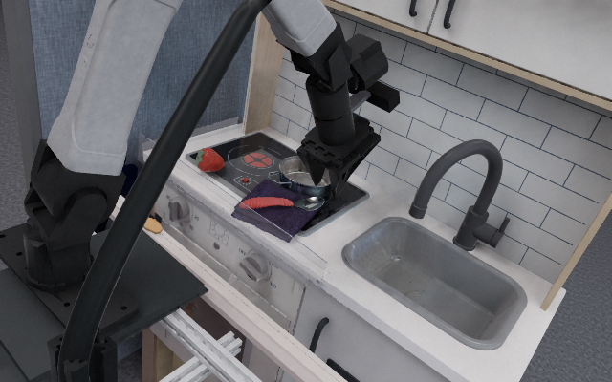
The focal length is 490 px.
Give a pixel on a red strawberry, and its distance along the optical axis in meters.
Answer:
(209, 159), 0.791 meters

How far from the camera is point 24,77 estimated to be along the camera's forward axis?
0.707m

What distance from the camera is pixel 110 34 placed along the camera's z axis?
1.389 feet

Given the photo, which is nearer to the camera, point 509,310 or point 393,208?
point 509,310

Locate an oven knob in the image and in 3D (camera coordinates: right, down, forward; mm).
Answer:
(253, 264), at (-78, 110, 732)

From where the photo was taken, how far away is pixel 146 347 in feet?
3.605

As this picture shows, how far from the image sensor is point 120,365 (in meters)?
1.206

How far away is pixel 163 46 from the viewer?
0.869 meters

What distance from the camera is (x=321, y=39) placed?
22.69 inches

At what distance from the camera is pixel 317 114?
0.687 m

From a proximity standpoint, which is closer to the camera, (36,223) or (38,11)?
(36,223)

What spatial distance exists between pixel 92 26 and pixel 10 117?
1.982m

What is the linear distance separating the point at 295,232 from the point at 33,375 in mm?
371

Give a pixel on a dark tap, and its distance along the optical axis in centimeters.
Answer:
(494, 242), 74.0 centimeters

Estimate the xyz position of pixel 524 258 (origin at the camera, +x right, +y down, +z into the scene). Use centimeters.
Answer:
(34.1, 10.5, 76.2)

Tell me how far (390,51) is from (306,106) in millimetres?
210

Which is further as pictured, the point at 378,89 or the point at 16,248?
the point at 378,89

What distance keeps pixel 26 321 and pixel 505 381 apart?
527 mm

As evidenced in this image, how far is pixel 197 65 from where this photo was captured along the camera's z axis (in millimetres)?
951

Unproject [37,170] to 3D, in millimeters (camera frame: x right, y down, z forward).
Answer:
(-267, -20, 486)
